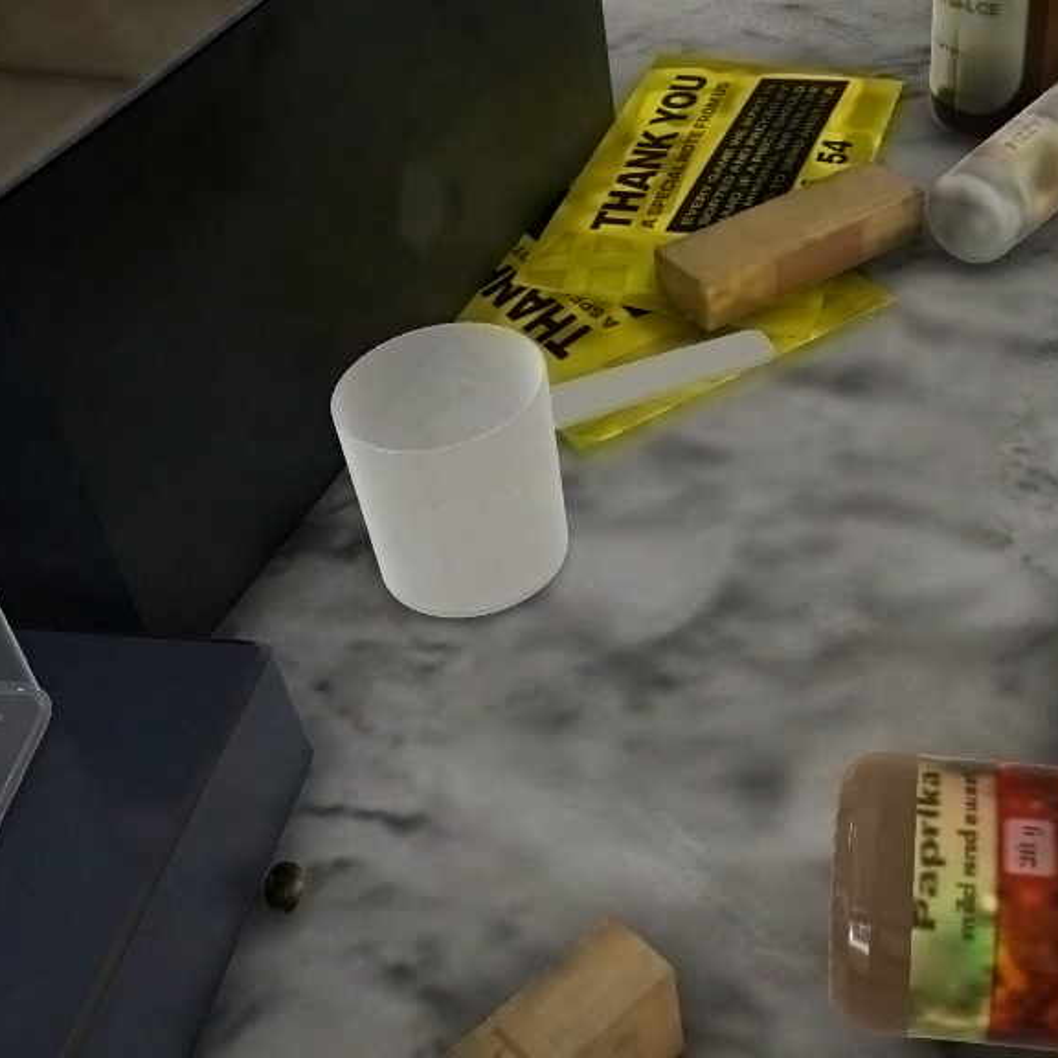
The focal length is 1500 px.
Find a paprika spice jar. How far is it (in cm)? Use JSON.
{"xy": [992, 922], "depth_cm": 22.2}
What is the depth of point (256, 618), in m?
0.346
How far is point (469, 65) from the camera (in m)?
0.404
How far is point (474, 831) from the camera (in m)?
0.294
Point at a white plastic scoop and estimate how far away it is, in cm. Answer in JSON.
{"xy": [450, 430], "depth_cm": 35.5}
